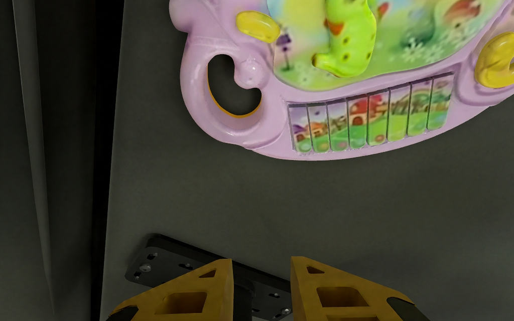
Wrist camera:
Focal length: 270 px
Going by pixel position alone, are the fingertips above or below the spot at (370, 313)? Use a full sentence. The fingertips appear above the spot at (370, 313) in the photo.
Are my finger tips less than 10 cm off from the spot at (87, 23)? No.
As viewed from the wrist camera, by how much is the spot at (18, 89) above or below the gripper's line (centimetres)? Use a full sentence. The gripper's vertical error to the spot at (18, 89), expressed in its own frame, is 4.3 cm up.
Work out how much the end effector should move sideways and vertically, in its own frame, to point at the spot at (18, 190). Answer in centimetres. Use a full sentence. In gripper coordinates, pointing the fingers straight at the spot at (18, 190) calls for a shift of 18.7 cm left and 3.7 cm down.
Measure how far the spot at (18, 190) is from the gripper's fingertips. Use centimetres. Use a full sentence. Right now, the spot at (18, 190) is 22.1 cm from the gripper tips.
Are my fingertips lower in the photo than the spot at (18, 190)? Yes.
